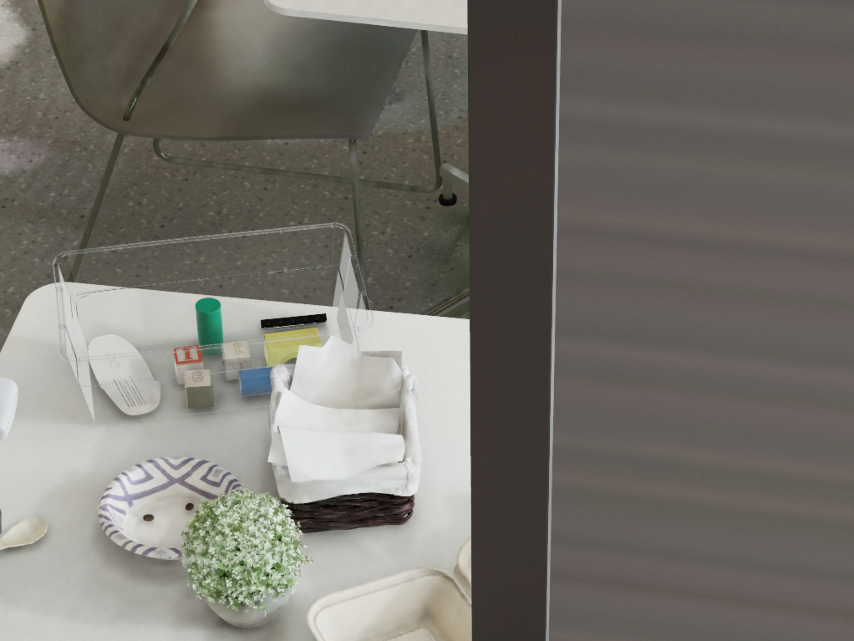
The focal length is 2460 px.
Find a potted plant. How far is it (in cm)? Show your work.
Position in the image: (245, 544)
Edge pixels: (195, 515), (291, 590)
Size in pixels = √((291 − 195)² + (590 − 515)²) = 122 px
Physical size ≈ 11.9 cm
Distance from the camera = focal length × physical size ÷ size in pixels = 2460 × 11.9 ÷ 122 = 240.0 cm
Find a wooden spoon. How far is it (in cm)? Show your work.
Position in the image: (37, 528)
Edge pixels: (0, 538), (46, 526)
Size in pixels = √((46 − 0)² + (538 − 526)²) = 48 px
Physical size ≈ 4.9 cm
Distance from the camera = focal length × physical size ÷ size in pixels = 2460 × 4.9 ÷ 48 = 251.1 cm
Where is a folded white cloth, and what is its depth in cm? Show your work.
Position in the image: (343, 460)
Edge pixels: (285, 453), (395, 461)
Size in pixels = √((395 − 285)² + (461 − 453)²) = 110 px
Physical size ≈ 11.0 cm
Distance from the camera = focal length × physical size ÷ size in pixels = 2460 × 11.0 ÷ 110 = 246.0 cm
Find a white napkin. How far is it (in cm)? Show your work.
Position in the image: (330, 381)
Edge pixels: (295, 364), (401, 387)
Size in pixels = √((401 − 295)² + (387 − 364)²) = 108 px
Physical size ≈ 11.4 cm
Distance from the camera = focal length × physical size ÷ size in pixels = 2460 × 11.4 ÷ 108 = 259.7 cm
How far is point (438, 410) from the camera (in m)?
2.653
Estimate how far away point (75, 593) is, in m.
2.446
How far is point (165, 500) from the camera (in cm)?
254.8
